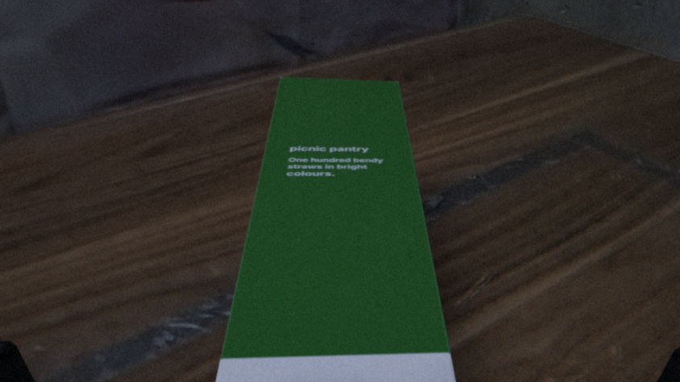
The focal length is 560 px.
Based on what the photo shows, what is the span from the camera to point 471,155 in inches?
16.26

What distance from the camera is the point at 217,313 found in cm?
28.3

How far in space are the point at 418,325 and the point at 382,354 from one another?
0.013 meters

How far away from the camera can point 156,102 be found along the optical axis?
486mm

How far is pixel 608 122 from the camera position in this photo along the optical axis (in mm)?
458

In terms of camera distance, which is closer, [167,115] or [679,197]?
[679,197]

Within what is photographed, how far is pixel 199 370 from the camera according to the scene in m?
0.254

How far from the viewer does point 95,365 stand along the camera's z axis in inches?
10.10

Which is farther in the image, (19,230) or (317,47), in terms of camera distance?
(317,47)

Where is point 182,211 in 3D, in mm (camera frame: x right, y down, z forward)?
(-98, 13, 354)

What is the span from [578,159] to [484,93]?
124 millimetres

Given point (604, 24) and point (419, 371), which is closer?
point (419, 371)

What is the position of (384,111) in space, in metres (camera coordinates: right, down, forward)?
(0.019, -0.033, 0.236)

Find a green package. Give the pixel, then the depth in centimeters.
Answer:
(331, 298), 14.9 centimeters

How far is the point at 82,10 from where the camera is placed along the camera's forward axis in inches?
16.66

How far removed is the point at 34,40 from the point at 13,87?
0.136 feet

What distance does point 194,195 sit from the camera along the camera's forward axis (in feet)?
1.210

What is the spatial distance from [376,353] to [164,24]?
397mm
